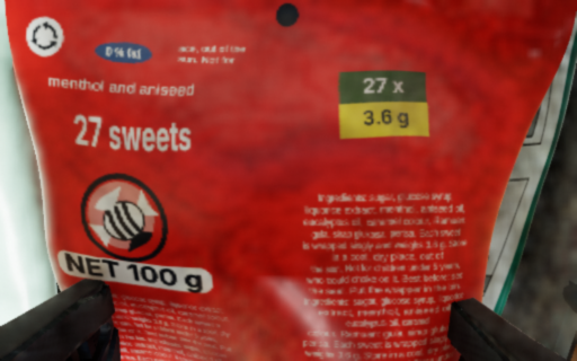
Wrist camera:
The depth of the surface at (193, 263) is 7.6 centimetres.
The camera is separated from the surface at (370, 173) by 7.4 centimetres.
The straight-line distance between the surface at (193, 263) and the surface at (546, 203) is 10.7 centimetres.
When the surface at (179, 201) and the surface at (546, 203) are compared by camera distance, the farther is the surface at (546, 203).
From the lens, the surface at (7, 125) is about 8.9 centimetres away.
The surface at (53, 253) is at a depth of 8.3 centimetres.
